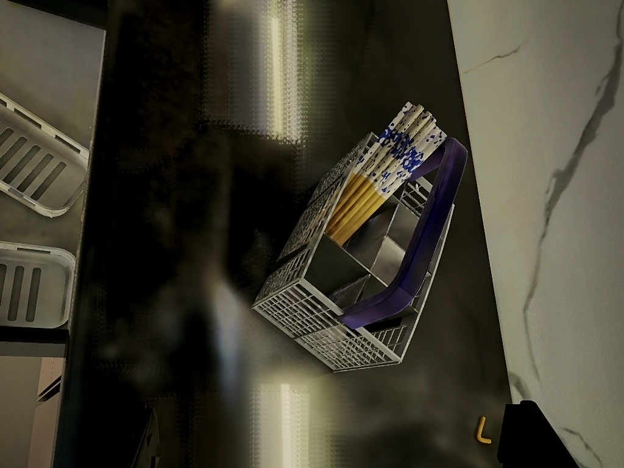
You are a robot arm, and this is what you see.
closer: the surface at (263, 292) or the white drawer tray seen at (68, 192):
The surface at (263, 292)
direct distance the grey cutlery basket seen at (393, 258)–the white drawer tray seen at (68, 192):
0.464 m
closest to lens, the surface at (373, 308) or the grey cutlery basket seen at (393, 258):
The surface at (373, 308)
